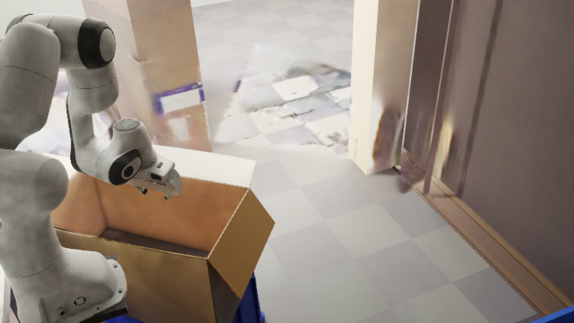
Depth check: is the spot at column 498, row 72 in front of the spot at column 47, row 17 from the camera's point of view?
no
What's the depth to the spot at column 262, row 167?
2.61 m
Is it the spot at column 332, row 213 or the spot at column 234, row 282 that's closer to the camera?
the spot at column 234, row 282
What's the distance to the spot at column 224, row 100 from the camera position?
3.19 m
